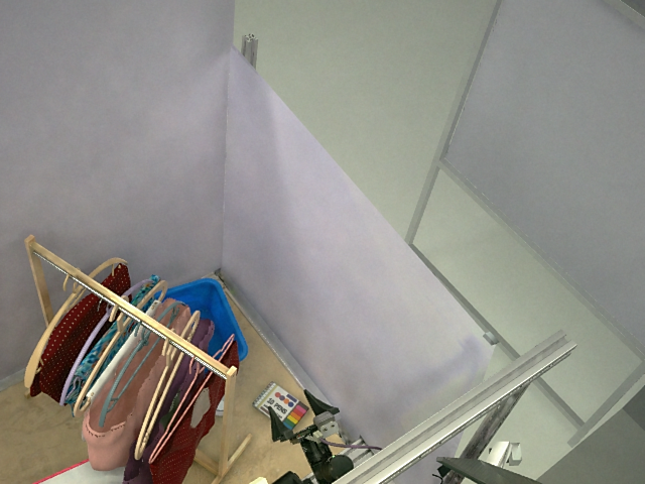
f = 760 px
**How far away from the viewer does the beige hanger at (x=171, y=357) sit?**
approx. 1.82 m

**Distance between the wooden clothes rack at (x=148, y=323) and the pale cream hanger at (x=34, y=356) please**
approx. 0.31 m

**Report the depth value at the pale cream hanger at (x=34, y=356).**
approx. 1.81 m

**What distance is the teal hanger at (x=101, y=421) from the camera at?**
approx. 1.77 m

